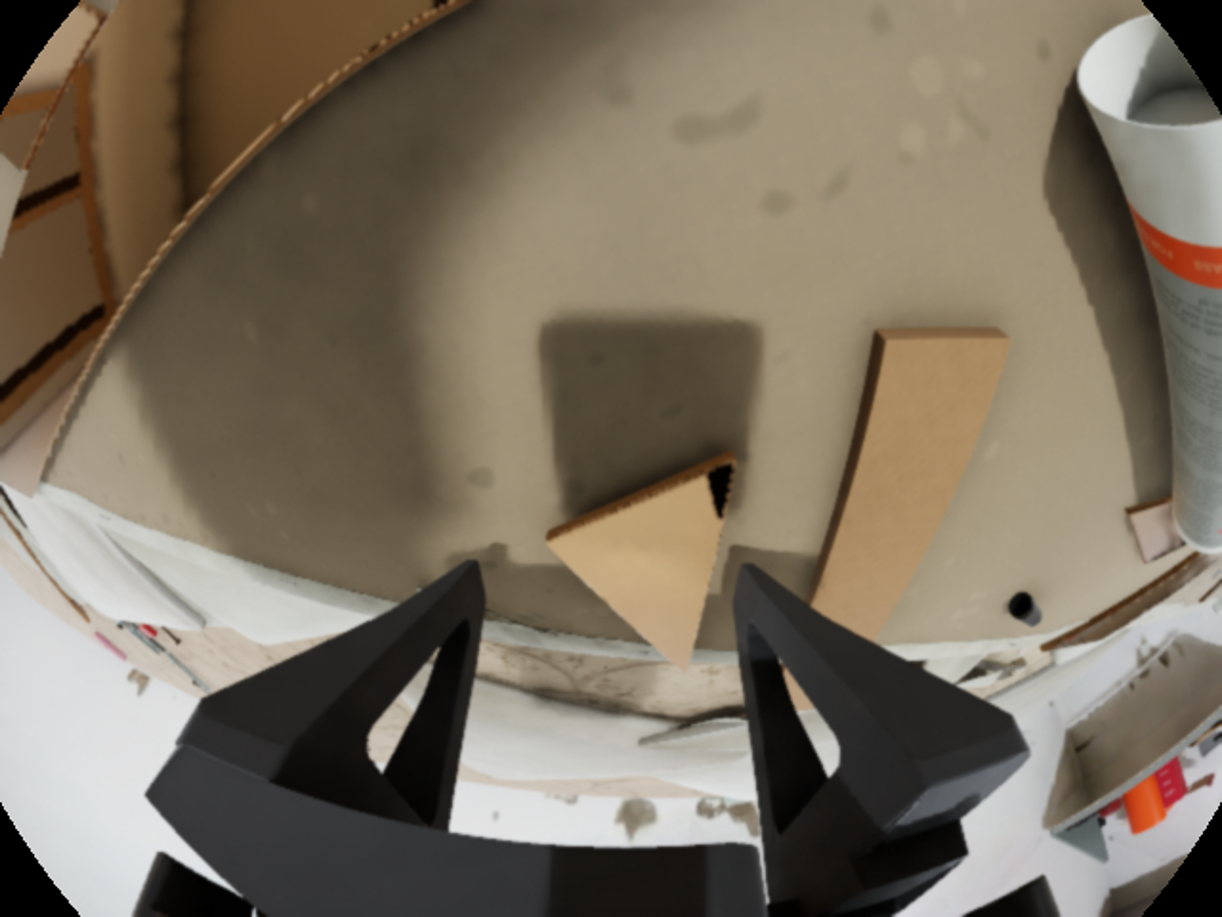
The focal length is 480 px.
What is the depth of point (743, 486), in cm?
11.8
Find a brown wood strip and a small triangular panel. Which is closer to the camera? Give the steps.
Brown wood strip: pixel (909, 438), depth ~ 9.9 cm
Small triangular panel: pixel (659, 530), depth ~ 12.2 cm
Depths: 9.9 < 12.2
Answer: brown wood strip
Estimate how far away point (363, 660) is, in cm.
6.1
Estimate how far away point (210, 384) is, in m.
0.098
